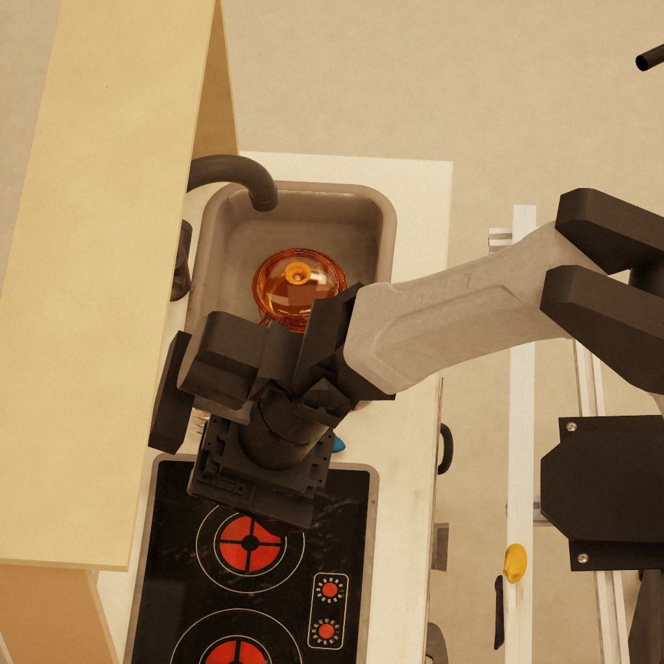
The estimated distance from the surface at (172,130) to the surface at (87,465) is 0.26 meters.
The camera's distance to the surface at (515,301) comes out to 1.30 meters.
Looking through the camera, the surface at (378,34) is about 2.88 meters away.
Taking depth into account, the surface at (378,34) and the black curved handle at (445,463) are 1.13 meters apart.
